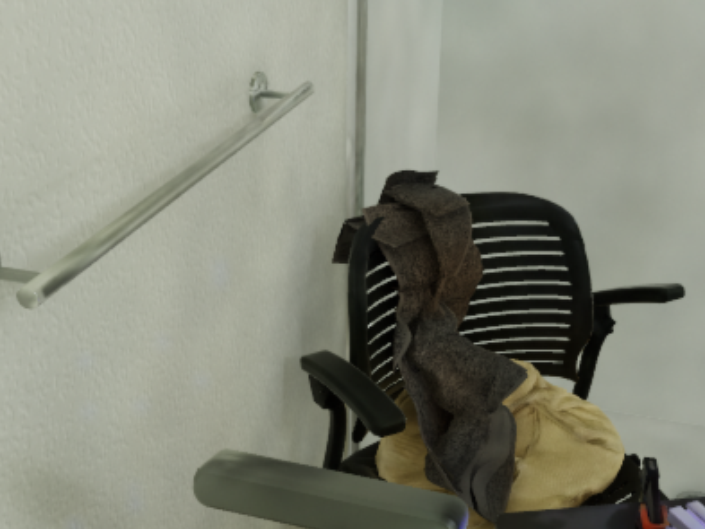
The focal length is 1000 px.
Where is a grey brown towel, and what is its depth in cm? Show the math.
Position in the image: (409, 201)
Edge pixels: (382, 190), (511, 485)
Apparent size = sqrt((511 - 382)^2 + (485 - 190)^2) = 322 px
Real size ≈ 50.9 cm
Distance = focal length * real size / apparent size = 1000 * 50.9 / 322 = 158.1 cm
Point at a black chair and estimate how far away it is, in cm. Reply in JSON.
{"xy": [591, 323], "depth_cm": 173.2}
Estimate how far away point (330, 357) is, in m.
1.51
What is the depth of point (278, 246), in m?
1.50
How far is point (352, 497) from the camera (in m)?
0.61
